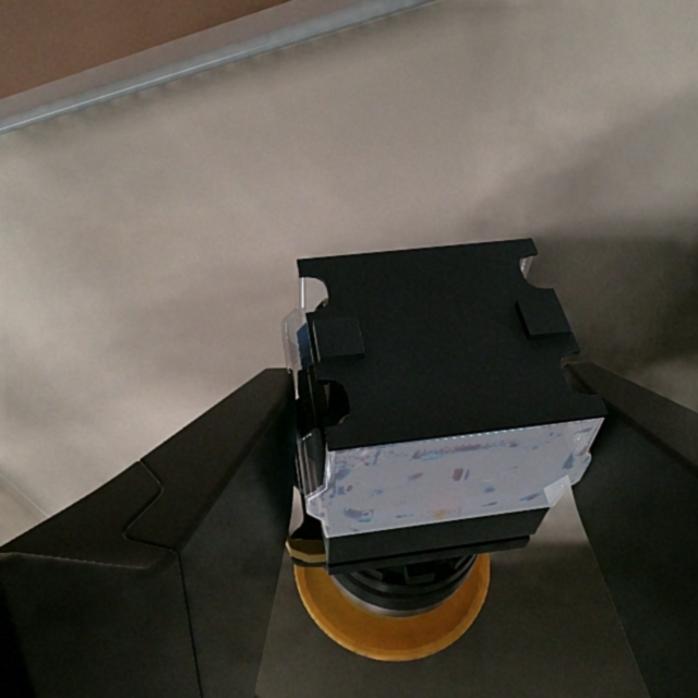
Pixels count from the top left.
The estimated depth of the yellow button at (x=394, y=477) from the camera is 9.0 cm.
The estimated depth of pixel (x=315, y=389) from the camera is 9.8 cm.
The estimated depth of pixel (x=514, y=50) from the camera is 10.3 cm.
The estimated depth of pixel (x=687, y=693) from the camera is 7.6 cm.
